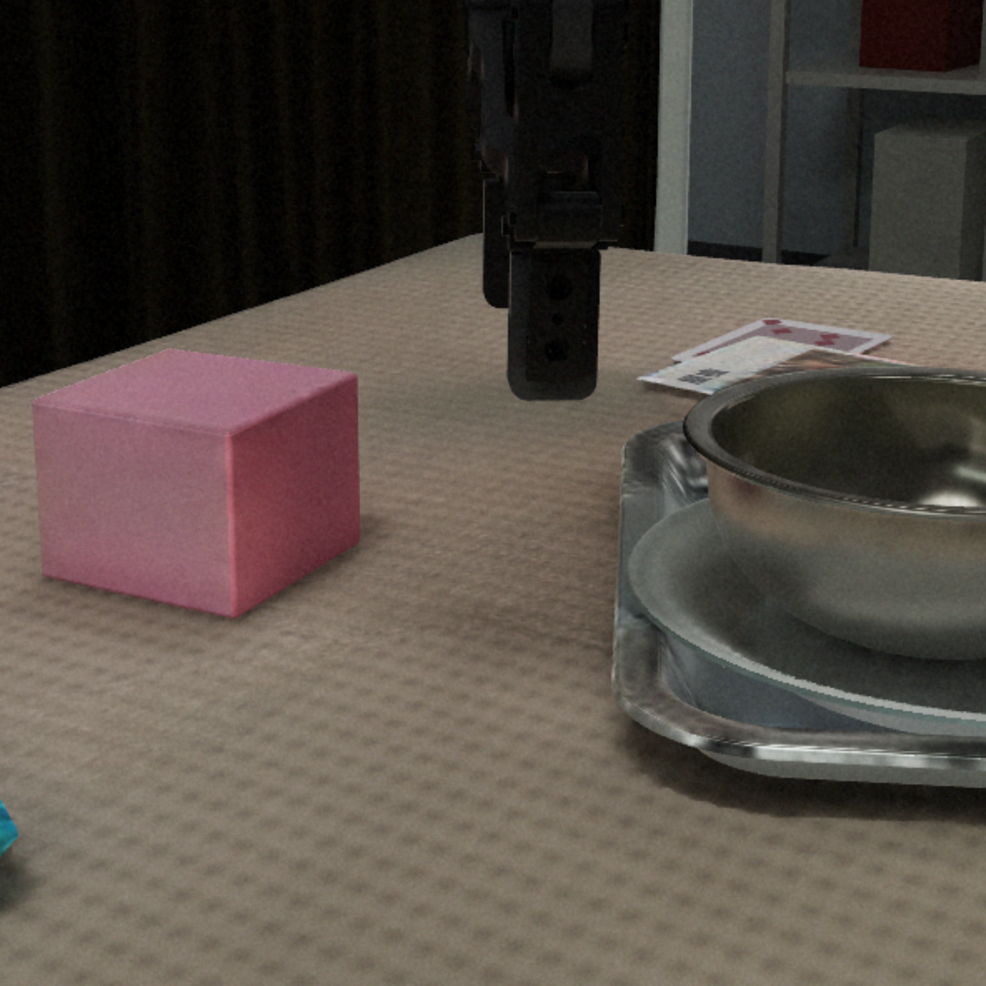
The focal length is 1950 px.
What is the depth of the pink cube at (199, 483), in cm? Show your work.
Actual size ≈ 9.8 cm
Edges: (36, 483), (359, 483)
Size in pixels = 359 − 36 = 323 px
Distance from the camera = focal length × actual size ÷ size in pixels = 1950 × 9.8 ÷ 323 = 59.2 cm
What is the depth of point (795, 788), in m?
0.46
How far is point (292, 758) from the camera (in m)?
0.47
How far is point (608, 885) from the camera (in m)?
0.41
